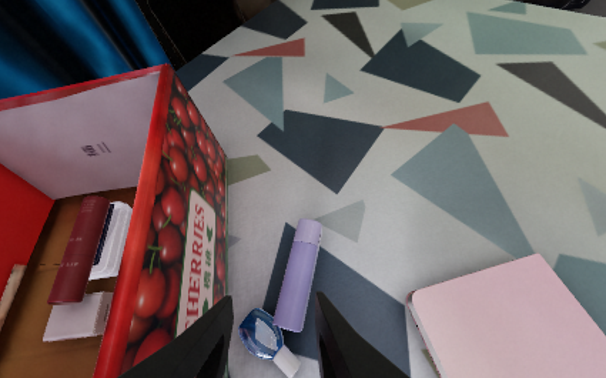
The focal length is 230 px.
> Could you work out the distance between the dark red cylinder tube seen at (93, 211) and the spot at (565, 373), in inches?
14.6
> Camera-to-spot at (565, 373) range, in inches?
5.7
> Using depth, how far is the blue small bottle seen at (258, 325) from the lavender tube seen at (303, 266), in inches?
2.3
